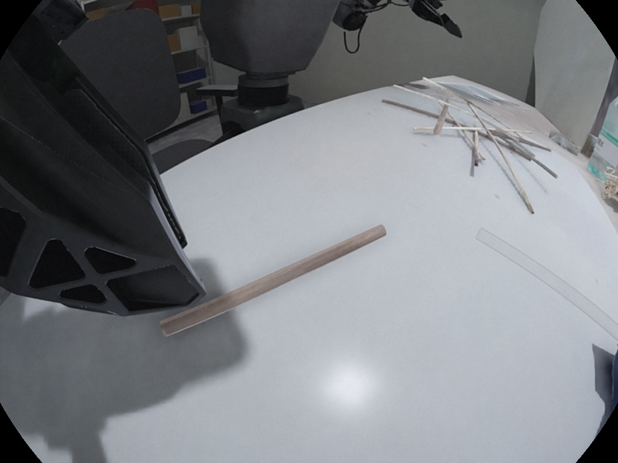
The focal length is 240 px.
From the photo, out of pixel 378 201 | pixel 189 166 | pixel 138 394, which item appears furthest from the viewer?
pixel 189 166

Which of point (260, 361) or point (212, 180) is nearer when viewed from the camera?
point (260, 361)

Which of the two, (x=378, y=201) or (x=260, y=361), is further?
(x=378, y=201)

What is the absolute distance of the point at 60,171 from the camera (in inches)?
0.73

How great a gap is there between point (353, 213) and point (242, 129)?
0.310 meters

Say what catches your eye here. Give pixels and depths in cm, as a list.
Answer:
- long wooden stick (509, 164): 15.6 cm

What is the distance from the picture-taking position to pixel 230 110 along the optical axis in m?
0.343

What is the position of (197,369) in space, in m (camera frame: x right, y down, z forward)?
(-0.036, 0.045, 0.064)

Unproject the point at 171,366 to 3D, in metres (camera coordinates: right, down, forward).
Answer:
(-0.046, 0.045, 0.064)

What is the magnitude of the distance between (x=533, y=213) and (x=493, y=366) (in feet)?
0.420

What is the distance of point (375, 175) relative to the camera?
0.480 ft

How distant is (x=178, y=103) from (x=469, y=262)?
109.0 centimetres

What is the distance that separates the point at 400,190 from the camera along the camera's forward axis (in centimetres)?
13.5

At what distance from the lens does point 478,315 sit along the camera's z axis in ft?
0.249

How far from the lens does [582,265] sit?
3.39 inches

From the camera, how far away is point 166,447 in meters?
0.043

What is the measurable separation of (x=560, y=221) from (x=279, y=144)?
23.6 centimetres

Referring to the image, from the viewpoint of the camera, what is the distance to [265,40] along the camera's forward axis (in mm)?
234
